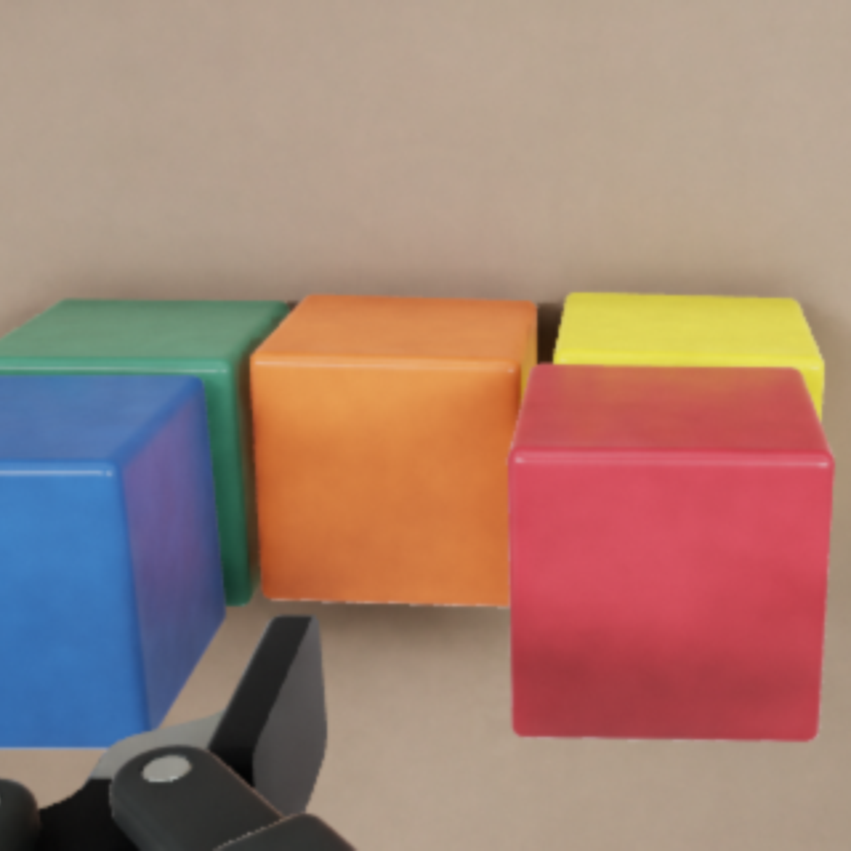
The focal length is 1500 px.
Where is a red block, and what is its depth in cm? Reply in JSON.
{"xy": [634, 554], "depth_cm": 23.0}
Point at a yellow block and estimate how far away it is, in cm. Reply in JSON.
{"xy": [692, 333], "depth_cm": 28.7}
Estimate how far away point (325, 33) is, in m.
0.304
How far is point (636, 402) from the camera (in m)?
0.249
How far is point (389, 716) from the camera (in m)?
0.352
